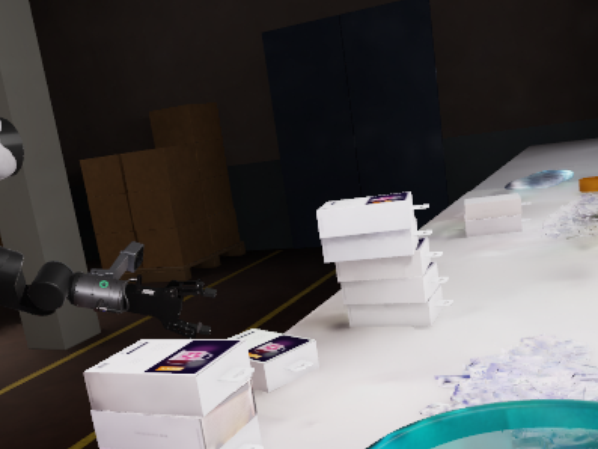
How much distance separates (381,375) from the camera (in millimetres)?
1014

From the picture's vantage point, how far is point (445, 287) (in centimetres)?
147.9

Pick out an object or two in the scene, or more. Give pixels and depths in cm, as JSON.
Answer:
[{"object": "closed box", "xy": [196, 387], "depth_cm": 70.8}]

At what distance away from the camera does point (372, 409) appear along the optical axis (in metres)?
0.900

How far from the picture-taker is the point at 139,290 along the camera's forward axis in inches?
42.78

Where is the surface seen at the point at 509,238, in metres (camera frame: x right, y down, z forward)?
(0.606, 0.049, 1.894)

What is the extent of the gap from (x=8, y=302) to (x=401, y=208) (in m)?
0.674

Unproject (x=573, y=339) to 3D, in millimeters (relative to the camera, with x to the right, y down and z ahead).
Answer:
(437, 187, 1039)

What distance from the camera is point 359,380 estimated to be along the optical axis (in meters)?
1.009

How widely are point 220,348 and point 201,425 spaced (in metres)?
0.105

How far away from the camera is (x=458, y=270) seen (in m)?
1.612

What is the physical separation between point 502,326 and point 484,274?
1.252ft

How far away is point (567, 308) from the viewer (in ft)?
3.981

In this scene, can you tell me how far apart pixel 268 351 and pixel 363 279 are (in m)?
0.267

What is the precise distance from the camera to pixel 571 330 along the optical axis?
3.590ft
